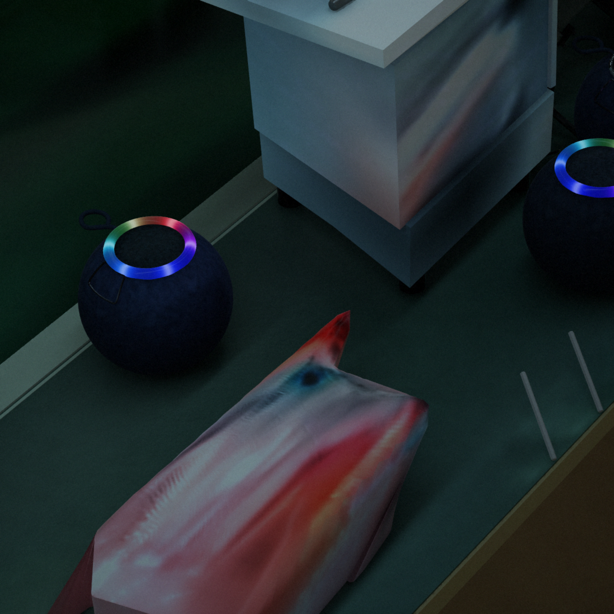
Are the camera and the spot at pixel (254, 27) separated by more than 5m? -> nope
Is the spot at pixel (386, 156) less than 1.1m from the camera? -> nope
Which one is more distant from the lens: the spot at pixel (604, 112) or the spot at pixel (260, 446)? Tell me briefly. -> The spot at pixel (604, 112) is further away.
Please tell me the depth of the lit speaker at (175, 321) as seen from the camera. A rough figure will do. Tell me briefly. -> 2.0m, roughly.
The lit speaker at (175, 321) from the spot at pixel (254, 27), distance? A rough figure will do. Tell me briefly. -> Around 0.3m.
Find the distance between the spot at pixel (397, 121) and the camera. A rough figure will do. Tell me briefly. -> The spot at pixel (397, 121) sits about 2.0m away.
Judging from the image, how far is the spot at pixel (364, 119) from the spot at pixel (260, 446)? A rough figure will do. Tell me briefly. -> My estimate is 0.3m.
